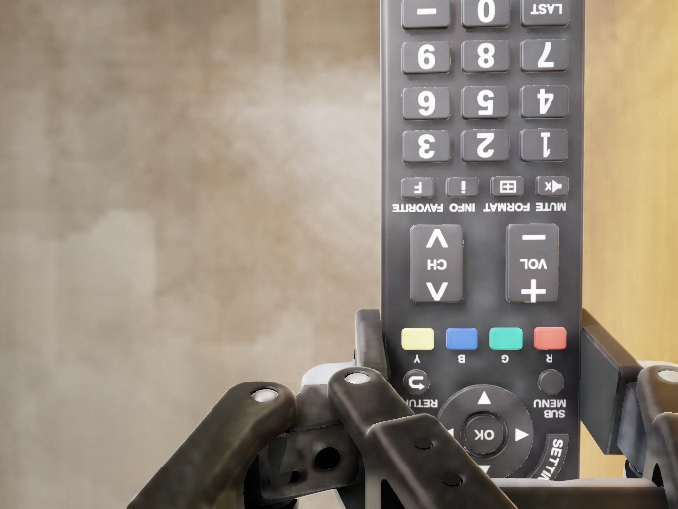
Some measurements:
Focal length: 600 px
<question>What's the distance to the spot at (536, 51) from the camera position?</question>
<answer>142 mm</answer>
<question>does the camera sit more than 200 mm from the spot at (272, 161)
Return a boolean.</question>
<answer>true</answer>
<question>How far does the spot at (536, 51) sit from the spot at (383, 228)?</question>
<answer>55 mm</answer>
